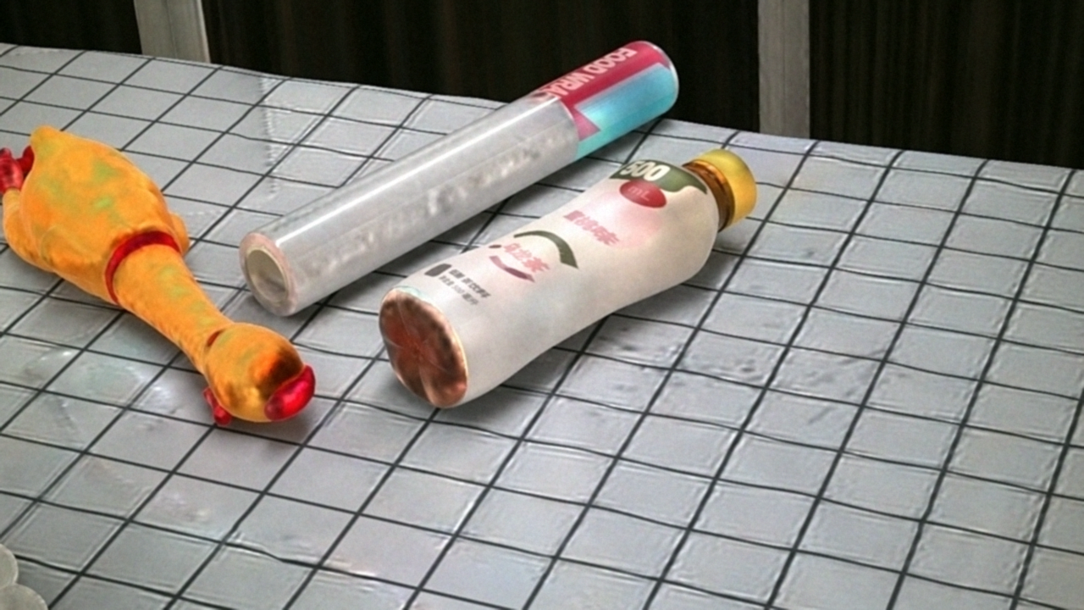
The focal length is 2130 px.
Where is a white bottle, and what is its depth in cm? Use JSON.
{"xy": [440, 345], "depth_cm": 98.2}
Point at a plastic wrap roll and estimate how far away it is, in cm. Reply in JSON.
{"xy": [470, 163], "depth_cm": 114.4}
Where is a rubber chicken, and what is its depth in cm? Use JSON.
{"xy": [111, 202], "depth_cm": 107.8}
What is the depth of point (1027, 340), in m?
1.052
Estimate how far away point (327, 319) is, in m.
1.088
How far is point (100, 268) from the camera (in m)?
1.071
